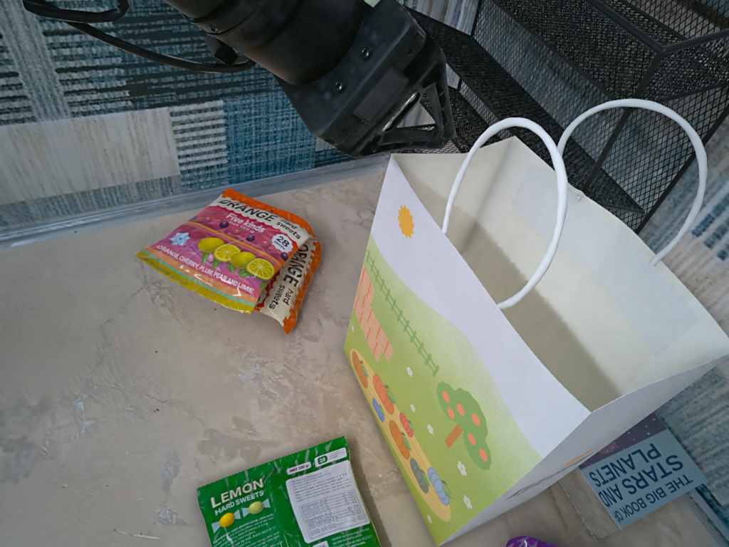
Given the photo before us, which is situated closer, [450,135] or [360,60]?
[360,60]

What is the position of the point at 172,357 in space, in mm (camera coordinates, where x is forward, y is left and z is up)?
(515, 200, -88)

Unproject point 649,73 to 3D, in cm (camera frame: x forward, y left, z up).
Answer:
(28.9, -16.6, 11.7)

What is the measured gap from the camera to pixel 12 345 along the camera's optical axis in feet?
1.641

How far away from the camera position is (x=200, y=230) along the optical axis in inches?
21.05

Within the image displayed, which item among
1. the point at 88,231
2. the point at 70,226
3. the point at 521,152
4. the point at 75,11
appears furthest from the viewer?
the point at 70,226

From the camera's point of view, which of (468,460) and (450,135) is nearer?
(450,135)

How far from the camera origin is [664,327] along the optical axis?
1.044 feet

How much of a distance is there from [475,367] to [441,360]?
41mm

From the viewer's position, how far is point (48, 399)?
1.546 ft

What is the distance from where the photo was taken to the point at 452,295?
1.016 feet

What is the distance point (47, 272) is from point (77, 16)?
1.492ft

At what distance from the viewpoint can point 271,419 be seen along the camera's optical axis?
19.18 inches

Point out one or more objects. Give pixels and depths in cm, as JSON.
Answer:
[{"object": "snack bag", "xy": [226, 254], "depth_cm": 51.3}, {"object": "black mesh shelf rack", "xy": [465, 52], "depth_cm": 54.1}, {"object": "paper bag", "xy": [462, 308], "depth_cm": 30.3}]

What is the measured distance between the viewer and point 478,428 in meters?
0.325

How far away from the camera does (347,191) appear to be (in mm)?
716

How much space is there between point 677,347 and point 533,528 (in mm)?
241

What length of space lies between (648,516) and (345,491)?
0.296 m
